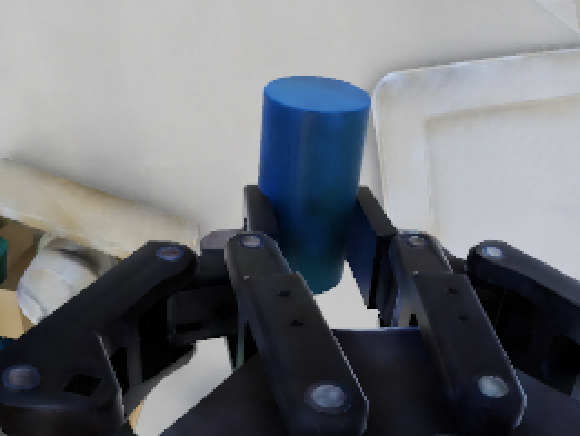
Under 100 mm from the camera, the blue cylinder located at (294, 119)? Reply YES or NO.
NO
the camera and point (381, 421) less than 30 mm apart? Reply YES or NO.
NO
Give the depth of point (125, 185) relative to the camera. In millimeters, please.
The camera is separated from point (125, 185) by 325 mm.
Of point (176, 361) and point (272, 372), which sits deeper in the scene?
Of point (176, 361) and point (272, 372), the one sitting further away is point (176, 361).
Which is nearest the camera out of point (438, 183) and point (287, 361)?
Checking point (438, 183) against point (287, 361), the one with less depth is point (287, 361).
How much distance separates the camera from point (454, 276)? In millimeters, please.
The distance from the camera to point (454, 276) is 111 mm.
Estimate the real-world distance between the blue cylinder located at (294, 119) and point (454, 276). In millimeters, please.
Between the blue cylinder located at (294, 119) and point (454, 276), the distance is 59 mm.
